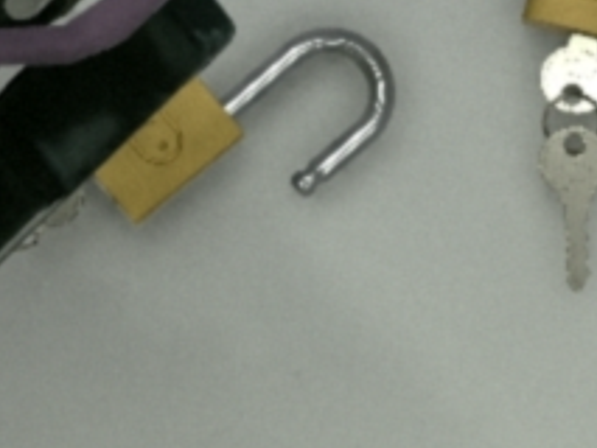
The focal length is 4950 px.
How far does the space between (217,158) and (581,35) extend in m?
0.08

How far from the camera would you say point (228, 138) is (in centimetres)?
107.7

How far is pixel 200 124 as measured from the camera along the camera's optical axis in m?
1.08

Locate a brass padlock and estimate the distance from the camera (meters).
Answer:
(135, 189), 1.074 meters

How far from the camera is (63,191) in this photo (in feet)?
2.92

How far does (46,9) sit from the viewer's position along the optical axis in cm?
85.2

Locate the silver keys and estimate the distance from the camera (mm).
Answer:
(589,68), 1083 mm

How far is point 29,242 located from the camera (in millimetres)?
1078

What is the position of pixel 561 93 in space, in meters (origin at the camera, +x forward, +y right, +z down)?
(1.083, 0.058, -0.029)

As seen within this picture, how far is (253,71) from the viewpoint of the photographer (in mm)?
1081

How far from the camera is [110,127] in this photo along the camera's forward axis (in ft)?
2.88

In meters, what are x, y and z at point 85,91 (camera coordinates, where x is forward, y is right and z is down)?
(0.878, -0.038, -0.024)

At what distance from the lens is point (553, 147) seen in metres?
1.08
